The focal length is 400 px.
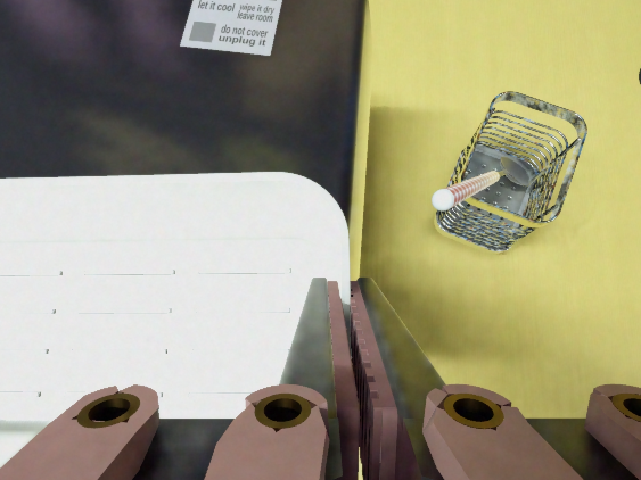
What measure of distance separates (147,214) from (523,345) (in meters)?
0.35

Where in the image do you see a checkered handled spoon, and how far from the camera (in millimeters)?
(514,170), 387 millimeters

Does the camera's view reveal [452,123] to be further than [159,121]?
Yes

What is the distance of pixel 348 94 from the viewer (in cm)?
21.0

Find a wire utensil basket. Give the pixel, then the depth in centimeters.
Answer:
[499,201], 38.9 centimeters

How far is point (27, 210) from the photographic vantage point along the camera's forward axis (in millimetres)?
121

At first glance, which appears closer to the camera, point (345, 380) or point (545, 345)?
point (345, 380)

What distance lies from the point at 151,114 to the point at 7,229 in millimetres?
97

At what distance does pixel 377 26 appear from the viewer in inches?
18.44

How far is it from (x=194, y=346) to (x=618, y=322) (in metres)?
0.39

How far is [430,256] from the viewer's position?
38.8 cm

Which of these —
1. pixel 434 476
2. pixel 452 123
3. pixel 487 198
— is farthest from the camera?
pixel 452 123

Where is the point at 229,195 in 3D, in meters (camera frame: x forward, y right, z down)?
(0.110, -0.025, -0.012)

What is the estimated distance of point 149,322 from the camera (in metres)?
0.14

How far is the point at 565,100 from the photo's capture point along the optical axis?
0.43 m

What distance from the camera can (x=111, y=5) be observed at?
0.754 ft

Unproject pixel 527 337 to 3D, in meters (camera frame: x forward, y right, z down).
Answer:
(0.362, 0.189, 0.089)

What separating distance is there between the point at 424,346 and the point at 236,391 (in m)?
0.27

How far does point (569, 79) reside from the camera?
43.7 cm
